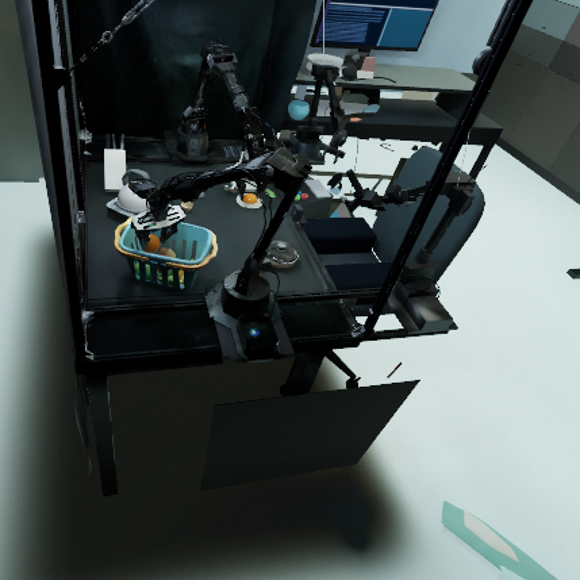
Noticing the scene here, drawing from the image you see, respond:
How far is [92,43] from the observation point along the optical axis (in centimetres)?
164.5

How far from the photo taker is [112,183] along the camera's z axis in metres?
1.572

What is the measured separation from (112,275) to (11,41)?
1.915 metres

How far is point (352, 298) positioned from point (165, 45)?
50.03 inches

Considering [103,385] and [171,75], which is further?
[171,75]

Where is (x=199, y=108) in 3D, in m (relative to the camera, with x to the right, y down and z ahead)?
(-0.357, -0.702, 1.770)

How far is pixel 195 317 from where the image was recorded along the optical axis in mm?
1235

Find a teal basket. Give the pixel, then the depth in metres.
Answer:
(208,241), 1.282 metres

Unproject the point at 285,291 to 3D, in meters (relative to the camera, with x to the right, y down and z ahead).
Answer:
(-0.018, 0.005, 1.395)

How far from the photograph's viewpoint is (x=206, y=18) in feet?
5.888

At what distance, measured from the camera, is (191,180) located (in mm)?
1052

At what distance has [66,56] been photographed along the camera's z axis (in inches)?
43.92

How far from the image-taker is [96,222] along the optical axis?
4.773 feet

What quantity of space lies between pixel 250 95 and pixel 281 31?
0.265 metres

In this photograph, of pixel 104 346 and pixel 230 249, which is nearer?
pixel 104 346

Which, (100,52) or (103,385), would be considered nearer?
(103,385)

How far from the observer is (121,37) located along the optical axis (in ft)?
5.489

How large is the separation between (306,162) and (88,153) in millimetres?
1143
